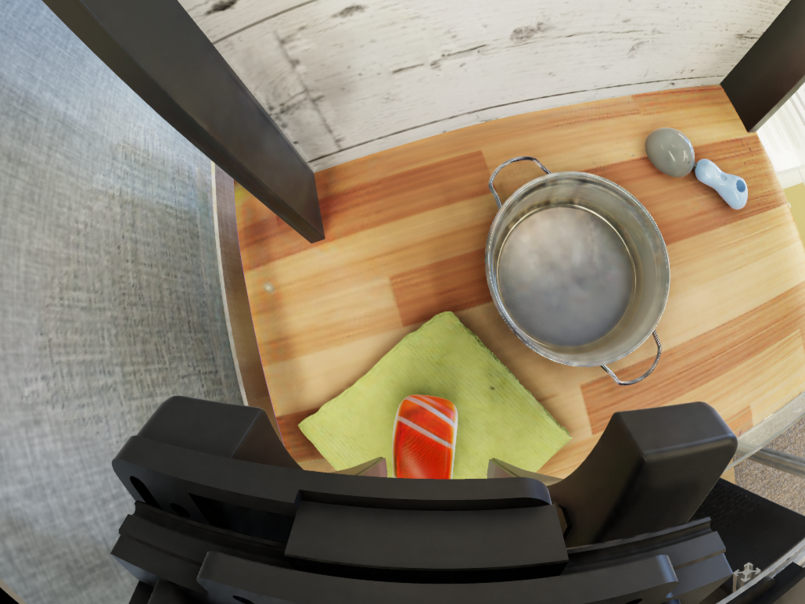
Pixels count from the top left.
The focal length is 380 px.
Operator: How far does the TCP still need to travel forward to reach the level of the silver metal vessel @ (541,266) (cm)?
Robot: About 8.3 cm.
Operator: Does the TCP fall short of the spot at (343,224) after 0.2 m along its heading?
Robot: No.
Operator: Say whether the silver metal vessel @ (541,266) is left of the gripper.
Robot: No.
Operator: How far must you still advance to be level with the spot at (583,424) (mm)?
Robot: About 36 mm.
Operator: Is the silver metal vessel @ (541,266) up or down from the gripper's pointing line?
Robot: Up.
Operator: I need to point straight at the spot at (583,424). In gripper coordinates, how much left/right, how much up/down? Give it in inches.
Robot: Right 3.1 in, then down 0.6 in.
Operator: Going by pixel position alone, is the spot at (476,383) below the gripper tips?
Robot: No.
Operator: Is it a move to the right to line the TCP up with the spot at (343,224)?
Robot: No.
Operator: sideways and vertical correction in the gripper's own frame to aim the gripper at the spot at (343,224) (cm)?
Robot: Left 5.5 cm, then up 7.8 cm.
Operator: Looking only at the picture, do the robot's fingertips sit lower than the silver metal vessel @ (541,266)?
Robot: Yes.
